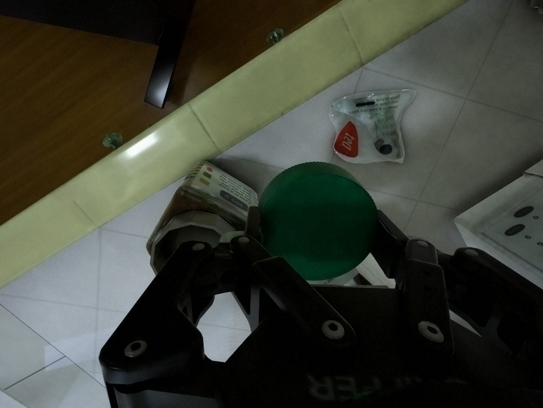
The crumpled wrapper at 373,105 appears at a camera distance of 27.1 cm.
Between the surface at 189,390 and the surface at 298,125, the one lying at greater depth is the surface at 298,125.
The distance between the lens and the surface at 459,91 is 27.7 cm.
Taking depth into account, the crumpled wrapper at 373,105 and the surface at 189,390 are 27.0 cm apart.
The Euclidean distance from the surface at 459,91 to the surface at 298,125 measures 15.8 cm.
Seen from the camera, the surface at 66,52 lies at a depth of 103.1 cm.
